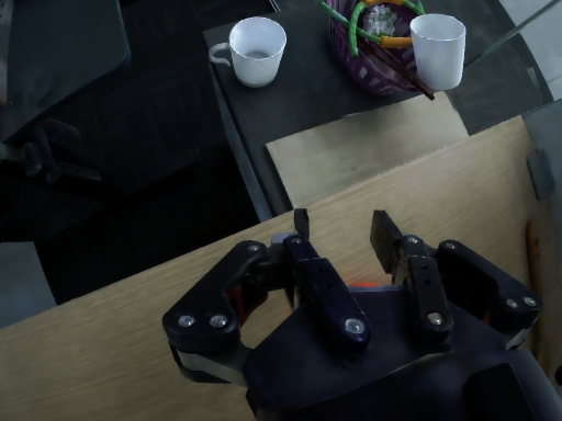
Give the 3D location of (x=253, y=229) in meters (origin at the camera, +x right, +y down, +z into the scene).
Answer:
(-0.021, 0.014, 0.214)

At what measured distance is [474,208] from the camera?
241 mm

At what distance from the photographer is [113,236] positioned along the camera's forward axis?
897 mm

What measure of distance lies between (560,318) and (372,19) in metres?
0.556

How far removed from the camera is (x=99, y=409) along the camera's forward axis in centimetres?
18.5

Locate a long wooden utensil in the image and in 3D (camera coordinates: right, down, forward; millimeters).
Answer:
[536, 279], at (312, 84, 243)

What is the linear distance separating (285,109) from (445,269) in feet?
1.118

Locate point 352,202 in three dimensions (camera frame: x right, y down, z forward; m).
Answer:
(0.058, -0.007, 0.225)

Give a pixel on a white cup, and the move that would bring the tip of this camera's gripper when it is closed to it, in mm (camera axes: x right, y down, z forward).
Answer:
(439, 42), offset (148, -202, 83)

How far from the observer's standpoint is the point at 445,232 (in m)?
0.235

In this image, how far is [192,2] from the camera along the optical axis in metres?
0.983

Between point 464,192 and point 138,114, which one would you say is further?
point 138,114

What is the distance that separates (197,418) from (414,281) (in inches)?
8.94

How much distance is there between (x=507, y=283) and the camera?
8.6 centimetres

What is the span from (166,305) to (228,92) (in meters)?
0.311

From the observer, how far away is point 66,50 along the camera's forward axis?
20.5 centimetres

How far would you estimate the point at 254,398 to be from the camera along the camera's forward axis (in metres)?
0.061

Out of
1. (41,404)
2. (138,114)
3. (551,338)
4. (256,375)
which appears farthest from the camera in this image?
(138,114)

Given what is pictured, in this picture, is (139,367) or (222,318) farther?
(139,367)
